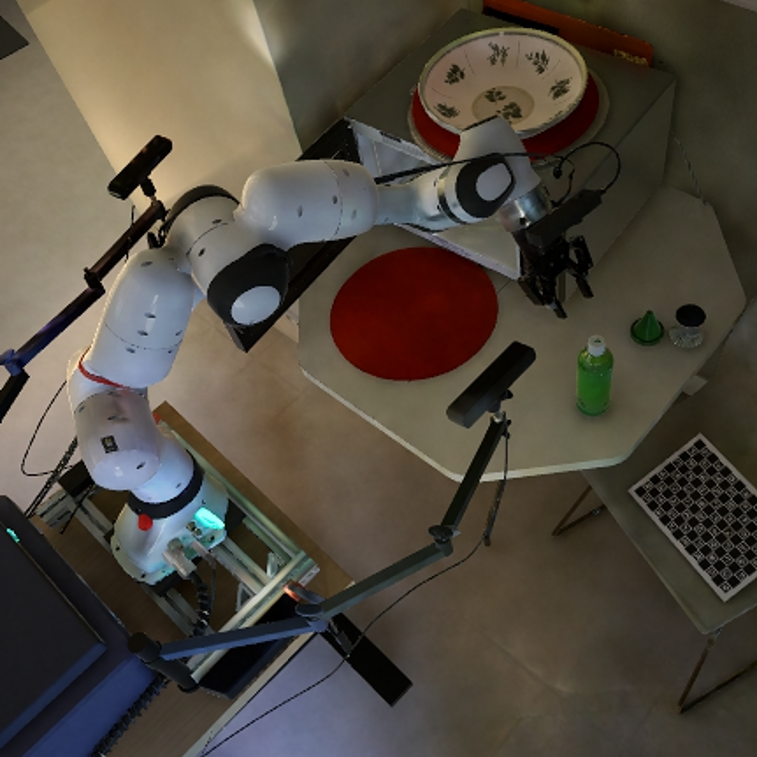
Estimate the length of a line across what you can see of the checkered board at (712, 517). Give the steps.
True span ≈ 19.9 cm
Edge pixels: (678, 548), (751, 484)
Apparent span = √((751 - 678)² + (548 - 484)²) = 97 px
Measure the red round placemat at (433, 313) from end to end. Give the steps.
True span ≈ 37.3 cm
Edge pixels: (330, 313), (498, 313)
Apparent span = 498 - 330 = 168 px
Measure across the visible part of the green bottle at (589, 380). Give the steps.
True span ≈ 6.3 cm
Edge pixels: (576, 379), (610, 382)
Apparent span = √((610 - 576)² + (382 - 379)²) = 34 px
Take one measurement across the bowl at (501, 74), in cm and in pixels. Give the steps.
True span ≈ 32.8 cm
Edge pixels: (418, 83), (586, 83)
Apparent span = 586 - 418 = 168 px
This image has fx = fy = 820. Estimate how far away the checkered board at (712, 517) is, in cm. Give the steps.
Depth = focal length · true span / apparent span = 820 · 19.9 / 97 = 168.2 cm
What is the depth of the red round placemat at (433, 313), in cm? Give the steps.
Depth = focal length · true span / apparent span = 820 · 37.3 / 168 = 182.1 cm
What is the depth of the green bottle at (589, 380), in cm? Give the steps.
Depth = focal length · true span / apparent span = 820 · 6.3 / 34 = 151.9 cm
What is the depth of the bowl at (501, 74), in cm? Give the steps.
Depth = focal length · true span / apparent span = 820 · 32.8 / 168 = 160.1 cm
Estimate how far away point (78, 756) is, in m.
1.312
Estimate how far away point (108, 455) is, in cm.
115.5
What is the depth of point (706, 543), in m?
1.681
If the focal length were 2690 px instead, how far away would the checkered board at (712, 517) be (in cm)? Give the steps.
Depth = focal length · true span / apparent span = 2690 · 19.9 / 97 = 551.9 cm
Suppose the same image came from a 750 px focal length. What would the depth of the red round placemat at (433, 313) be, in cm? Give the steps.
Depth = focal length · true span / apparent span = 750 · 37.3 / 168 = 166.5 cm
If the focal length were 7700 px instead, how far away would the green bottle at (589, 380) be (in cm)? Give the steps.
Depth = focal length · true span / apparent span = 7700 · 6.3 / 34 = 1426.8 cm
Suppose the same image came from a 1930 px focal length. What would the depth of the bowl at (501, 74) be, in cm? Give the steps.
Depth = focal length · true span / apparent span = 1930 · 32.8 / 168 = 376.8 cm
